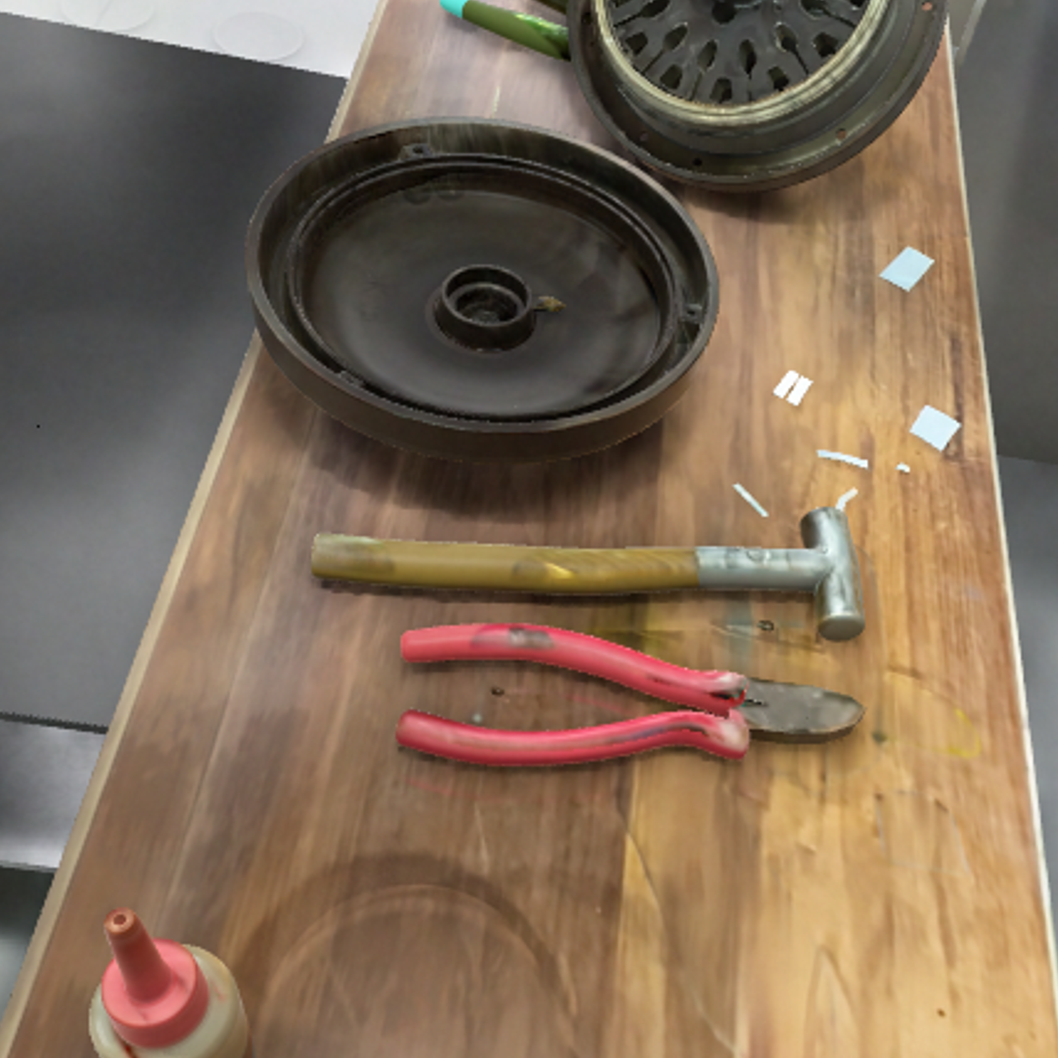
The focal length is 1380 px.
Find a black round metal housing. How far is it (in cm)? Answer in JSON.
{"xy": [441, 362], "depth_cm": 60.4}
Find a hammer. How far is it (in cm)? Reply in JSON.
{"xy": [836, 550], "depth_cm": 58.6}
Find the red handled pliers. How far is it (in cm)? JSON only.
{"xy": [735, 693], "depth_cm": 53.6}
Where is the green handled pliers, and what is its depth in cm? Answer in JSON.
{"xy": [456, 3], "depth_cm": 79.8}
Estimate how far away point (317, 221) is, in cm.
61.5
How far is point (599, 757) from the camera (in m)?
0.518
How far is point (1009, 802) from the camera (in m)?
0.547
